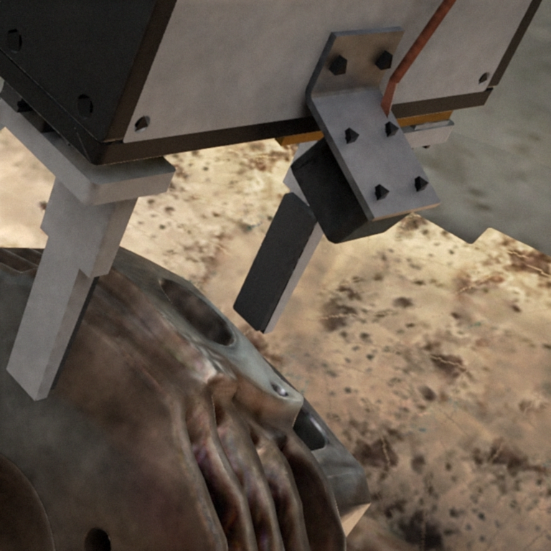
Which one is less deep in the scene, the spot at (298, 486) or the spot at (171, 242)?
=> spot at (298, 486)
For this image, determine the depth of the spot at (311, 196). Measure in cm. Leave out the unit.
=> 38.7
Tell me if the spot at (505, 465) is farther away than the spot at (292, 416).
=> yep
